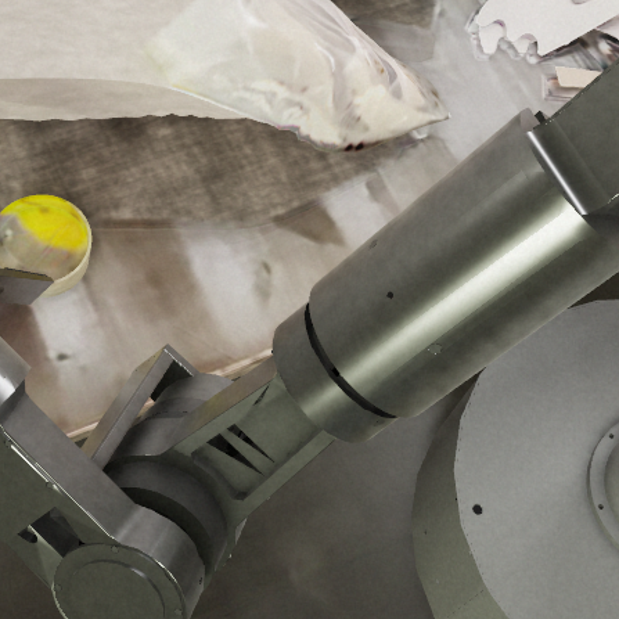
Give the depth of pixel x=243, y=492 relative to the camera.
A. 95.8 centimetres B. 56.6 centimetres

B. 56.6 centimetres

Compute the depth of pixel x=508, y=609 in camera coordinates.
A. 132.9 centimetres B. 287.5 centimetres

A. 132.9 centimetres

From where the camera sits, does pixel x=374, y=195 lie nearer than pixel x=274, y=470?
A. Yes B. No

B. No

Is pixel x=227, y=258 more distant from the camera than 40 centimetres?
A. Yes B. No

A. Yes

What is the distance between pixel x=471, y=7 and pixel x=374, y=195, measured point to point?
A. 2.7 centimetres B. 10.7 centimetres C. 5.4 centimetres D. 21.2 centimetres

D. 21.2 centimetres

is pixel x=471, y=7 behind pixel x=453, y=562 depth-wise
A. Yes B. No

B. No

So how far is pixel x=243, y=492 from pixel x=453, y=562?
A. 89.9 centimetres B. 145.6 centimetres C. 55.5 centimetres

A. 89.9 centimetres

